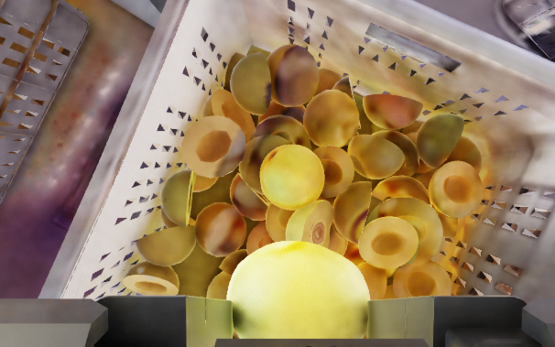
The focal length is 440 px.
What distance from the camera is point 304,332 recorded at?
0.170m

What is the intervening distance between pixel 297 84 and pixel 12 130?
34.5 cm

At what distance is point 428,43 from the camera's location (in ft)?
1.076

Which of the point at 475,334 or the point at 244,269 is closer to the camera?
the point at 475,334

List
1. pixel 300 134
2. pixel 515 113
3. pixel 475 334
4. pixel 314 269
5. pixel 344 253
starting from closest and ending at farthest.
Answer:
pixel 475 334 < pixel 314 269 < pixel 515 113 < pixel 300 134 < pixel 344 253

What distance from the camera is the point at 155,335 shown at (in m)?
0.129

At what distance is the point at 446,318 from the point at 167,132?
1.041ft

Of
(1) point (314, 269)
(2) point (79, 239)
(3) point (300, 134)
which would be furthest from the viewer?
(3) point (300, 134)

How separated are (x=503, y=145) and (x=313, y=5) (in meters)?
0.271

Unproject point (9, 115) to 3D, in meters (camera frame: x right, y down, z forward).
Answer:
(-0.308, -0.066, 0.511)

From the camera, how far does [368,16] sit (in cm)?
32.7

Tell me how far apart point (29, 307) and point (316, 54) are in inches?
16.58

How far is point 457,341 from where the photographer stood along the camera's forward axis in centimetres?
12.2

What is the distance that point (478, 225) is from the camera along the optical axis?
471mm

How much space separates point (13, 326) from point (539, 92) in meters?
0.348

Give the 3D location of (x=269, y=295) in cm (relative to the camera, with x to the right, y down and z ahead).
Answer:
(-0.3, 4.8, 17.4)

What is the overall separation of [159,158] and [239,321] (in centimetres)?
25.8

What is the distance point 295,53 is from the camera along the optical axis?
17.77 inches

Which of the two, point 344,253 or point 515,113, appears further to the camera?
point 344,253

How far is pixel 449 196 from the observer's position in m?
0.471

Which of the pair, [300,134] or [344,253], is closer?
[300,134]

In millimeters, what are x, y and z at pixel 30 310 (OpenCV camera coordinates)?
(-64, 36, 115)

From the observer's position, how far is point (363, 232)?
42.9 cm
